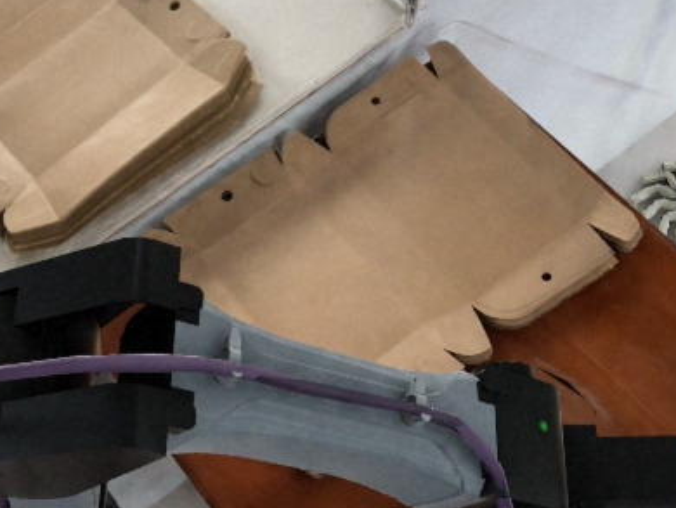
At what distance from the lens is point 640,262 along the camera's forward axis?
891 mm

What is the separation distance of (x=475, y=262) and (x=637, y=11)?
61.3 centimetres

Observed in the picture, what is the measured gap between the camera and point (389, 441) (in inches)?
17.99

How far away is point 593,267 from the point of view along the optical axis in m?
0.875

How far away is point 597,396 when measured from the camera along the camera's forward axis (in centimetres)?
83.9

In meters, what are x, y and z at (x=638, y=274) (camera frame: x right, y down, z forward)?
(0.252, 0.019, 0.886)

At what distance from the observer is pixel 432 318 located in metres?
0.862

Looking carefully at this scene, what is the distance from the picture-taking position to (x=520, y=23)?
1.148 m

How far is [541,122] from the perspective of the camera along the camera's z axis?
1.408 m

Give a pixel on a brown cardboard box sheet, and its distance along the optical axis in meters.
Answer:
[479, 184], 0.918 meters

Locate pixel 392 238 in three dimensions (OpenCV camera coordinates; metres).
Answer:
(0.047, -0.013, 0.898)

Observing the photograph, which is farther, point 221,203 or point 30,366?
point 221,203

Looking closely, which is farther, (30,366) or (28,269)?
(28,269)

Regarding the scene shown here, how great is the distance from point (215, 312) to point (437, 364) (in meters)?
0.445

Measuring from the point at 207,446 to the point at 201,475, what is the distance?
0.410 m

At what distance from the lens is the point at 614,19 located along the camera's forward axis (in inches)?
51.81

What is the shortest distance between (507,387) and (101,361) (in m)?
0.222
